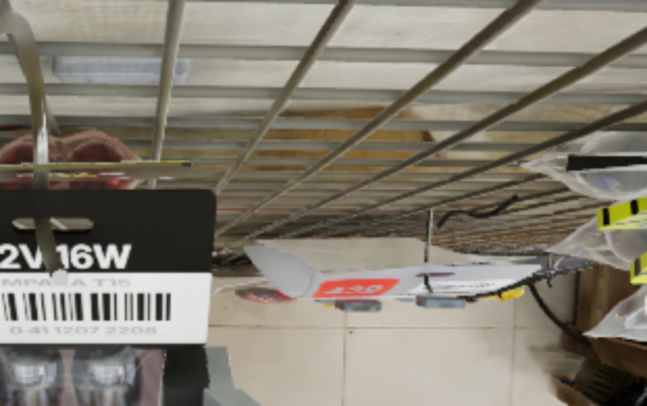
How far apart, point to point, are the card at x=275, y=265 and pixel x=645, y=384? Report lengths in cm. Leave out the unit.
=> 112.8
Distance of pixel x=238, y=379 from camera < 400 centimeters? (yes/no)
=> Yes.
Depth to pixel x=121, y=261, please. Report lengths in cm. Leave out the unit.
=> 14.3
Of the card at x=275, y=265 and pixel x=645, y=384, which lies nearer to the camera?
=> card at x=275, y=265
